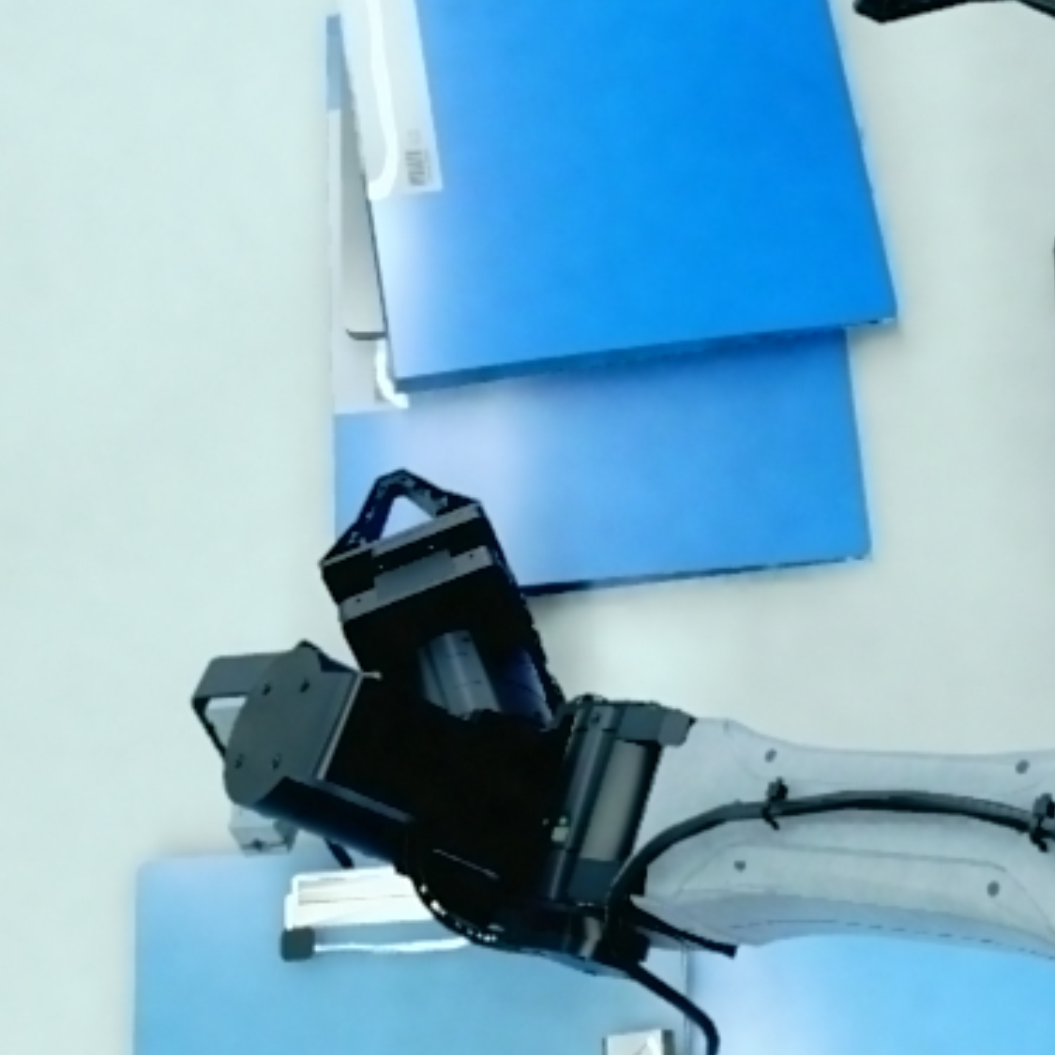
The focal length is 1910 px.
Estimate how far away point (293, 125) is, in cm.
93.8
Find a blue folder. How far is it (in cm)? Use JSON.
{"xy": [569, 63], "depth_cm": 89.6}
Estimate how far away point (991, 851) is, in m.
0.501
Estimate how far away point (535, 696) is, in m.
0.719
